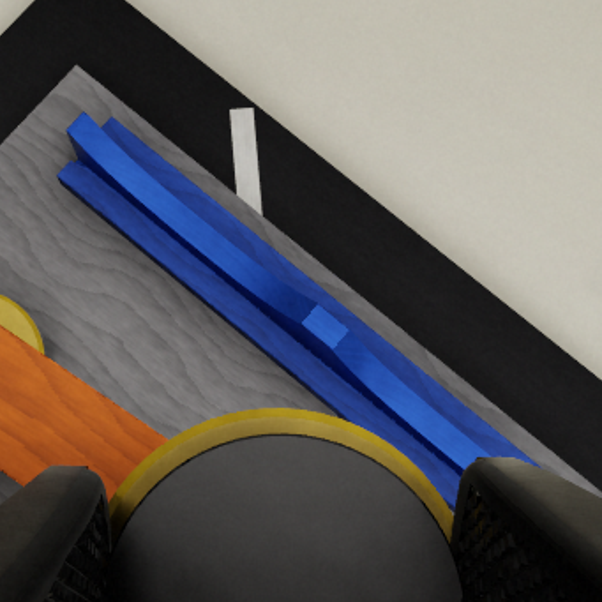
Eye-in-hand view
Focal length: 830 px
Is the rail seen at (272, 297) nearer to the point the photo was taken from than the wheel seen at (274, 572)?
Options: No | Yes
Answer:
No
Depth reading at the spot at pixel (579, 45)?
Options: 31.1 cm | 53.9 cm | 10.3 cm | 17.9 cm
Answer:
31.1 cm
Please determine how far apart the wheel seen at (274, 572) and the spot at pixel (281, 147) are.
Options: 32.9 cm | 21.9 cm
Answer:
21.9 cm
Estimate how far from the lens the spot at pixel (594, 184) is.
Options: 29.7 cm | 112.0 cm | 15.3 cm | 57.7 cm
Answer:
29.7 cm
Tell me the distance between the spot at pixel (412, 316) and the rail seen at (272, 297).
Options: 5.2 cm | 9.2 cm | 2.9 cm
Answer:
5.2 cm
